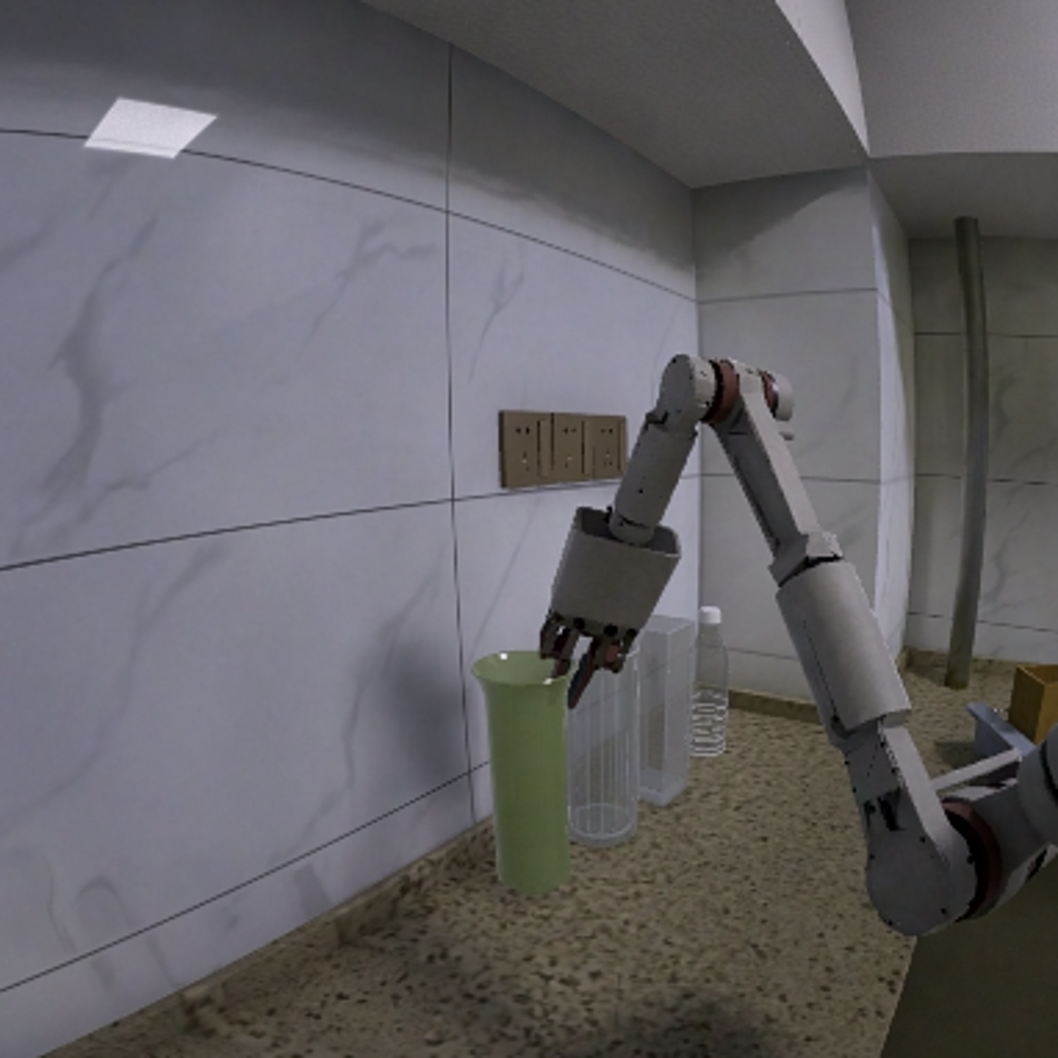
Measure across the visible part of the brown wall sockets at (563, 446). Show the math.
Real size ≈ 8.2 cm
Opposite edges: (563, 413), (563, 481)
Apparent size = 481 - 413 = 68 px
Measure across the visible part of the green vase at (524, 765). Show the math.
Real size ≈ 24.6 cm
Opposite edges: (524, 651), (524, 891)
Apparent size = 891 - 651 = 240 px
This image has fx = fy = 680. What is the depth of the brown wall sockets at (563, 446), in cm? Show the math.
Distance from the camera = focal length * real size / apparent size = 680 * 8.2 / 68 = 82.0 cm
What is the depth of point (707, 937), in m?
0.596
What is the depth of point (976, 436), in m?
1.093
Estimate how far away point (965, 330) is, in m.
1.068
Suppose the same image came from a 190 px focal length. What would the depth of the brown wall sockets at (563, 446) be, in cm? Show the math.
Distance from the camera = focal length * real size / apparent size = 190 * 8.2 / 68 = 22.9 cm
